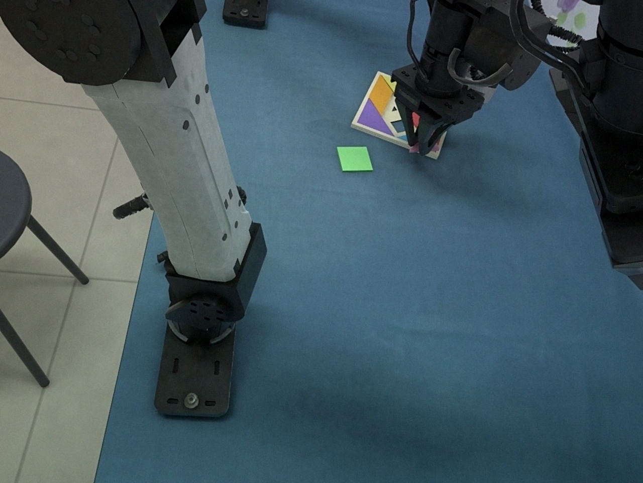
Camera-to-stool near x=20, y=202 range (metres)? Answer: about 0.940 m
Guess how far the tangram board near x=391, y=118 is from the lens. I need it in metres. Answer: about 0.799 m
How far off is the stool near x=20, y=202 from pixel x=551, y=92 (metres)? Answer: about 0.935 m
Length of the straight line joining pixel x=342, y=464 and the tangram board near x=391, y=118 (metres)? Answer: about 0.494 m
